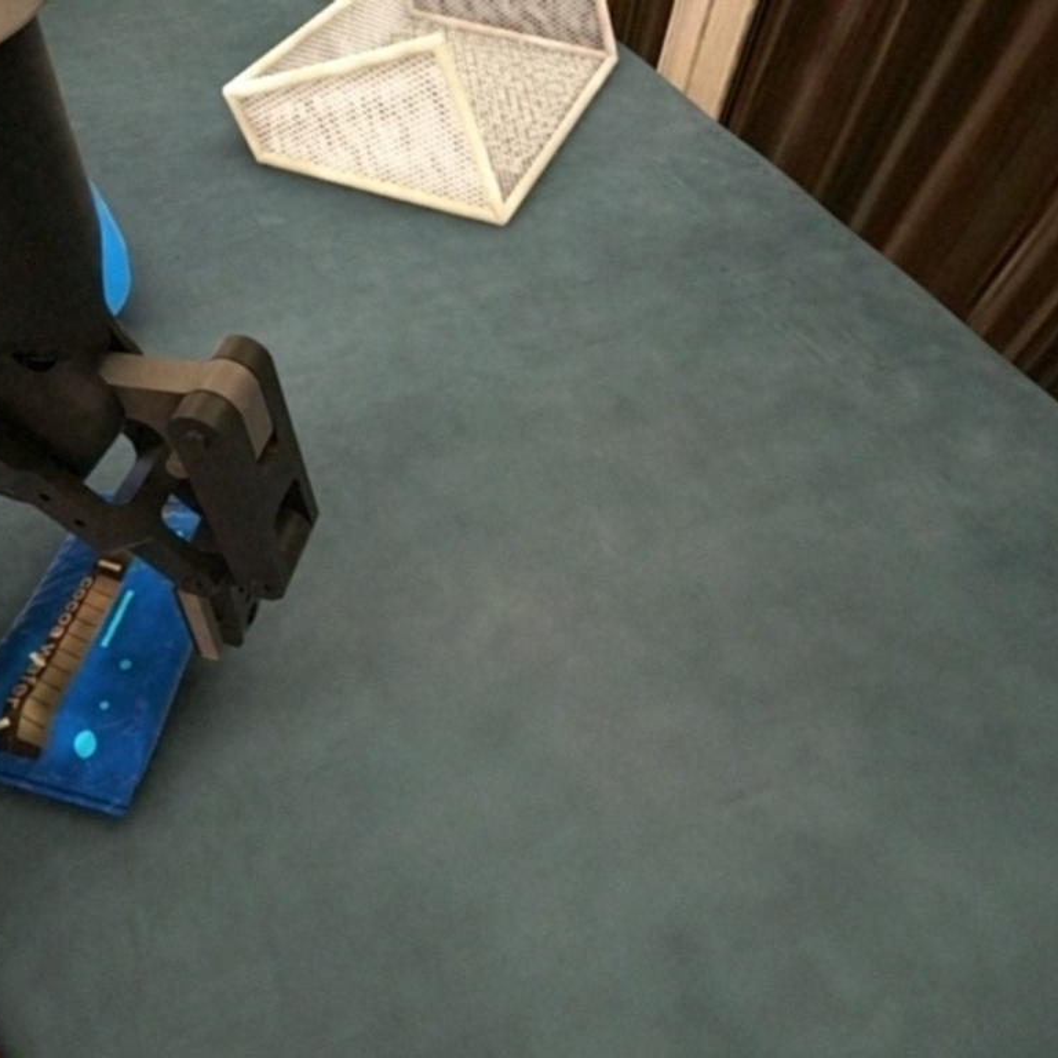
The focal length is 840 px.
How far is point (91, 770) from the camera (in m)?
0.241
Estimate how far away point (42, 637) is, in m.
0.259
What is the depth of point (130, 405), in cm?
16.7
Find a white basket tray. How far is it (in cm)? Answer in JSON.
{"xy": [331, 104], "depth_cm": 41.8}
